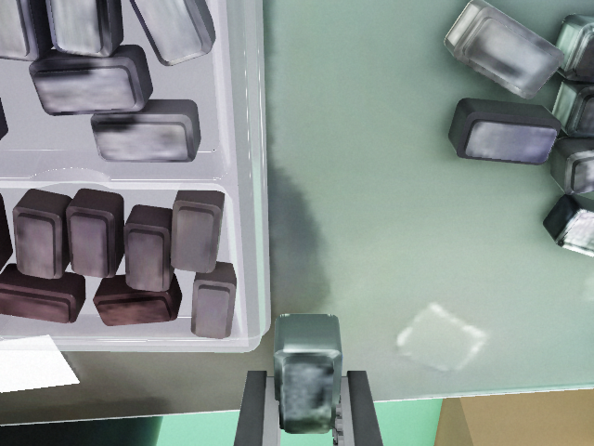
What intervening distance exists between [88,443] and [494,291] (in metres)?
0.287

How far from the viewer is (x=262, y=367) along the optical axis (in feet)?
0.716

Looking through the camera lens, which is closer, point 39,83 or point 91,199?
point 39,83

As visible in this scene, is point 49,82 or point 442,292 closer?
point 49,82

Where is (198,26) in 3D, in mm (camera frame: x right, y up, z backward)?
(-24, 47, -123)

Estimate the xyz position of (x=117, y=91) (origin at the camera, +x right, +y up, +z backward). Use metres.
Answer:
(-0.045, 0.033, -0.130)

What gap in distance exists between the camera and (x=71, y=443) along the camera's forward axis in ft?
1.104

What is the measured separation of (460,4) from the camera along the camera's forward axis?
0.136 m

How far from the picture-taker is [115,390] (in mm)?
227

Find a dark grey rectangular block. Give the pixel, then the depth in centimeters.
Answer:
(78, 89), 13.0 centimeters

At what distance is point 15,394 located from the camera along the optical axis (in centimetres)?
22.9

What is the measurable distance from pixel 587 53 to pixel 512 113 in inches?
0.88

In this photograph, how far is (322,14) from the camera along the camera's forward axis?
5.42 inches

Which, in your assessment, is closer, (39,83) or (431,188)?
(39,83)

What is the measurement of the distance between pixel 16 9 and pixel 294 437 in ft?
4.945

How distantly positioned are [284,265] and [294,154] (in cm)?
4.5

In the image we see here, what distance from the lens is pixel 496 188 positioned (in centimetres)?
16.8

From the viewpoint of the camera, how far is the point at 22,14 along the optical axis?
0.121 m
